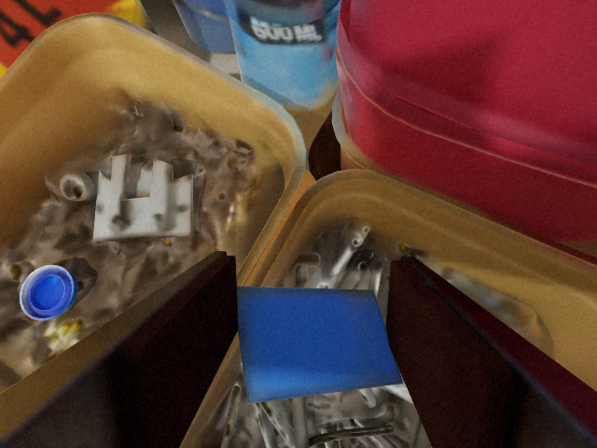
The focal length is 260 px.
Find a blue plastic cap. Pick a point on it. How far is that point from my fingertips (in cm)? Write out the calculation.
Where the fingertips would meet: pixel (310, 296), depth ≈ 7.5 cm
Blue plastic cap: pixel (61, 284), depth ≈ 14.9 cm
Ahead = object depth - fingertip depth = 14.9 - 7.5 = 7.4 cm
Right of the fingertips ≈ -13.8 cm
Down from the fingertips ≈ 1.4 cm
Distance = √(ahead² + right² + down²) = √(7.4² + (-13.8)² + 1.4²) = 15.7 cm
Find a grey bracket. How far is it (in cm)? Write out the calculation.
Pixel: (159, 218)
Edge pixels: (97, 198), (193, 198)
Size in pixels = 193 - 97 = 96 px
Real size ≈ 5.6 cm
Depth = focal length × real size / size in pixels = 260 × 5.6 / 96 = 15.2 cm
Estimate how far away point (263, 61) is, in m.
0.18
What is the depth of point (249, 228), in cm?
15.3
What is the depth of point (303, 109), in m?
0.21
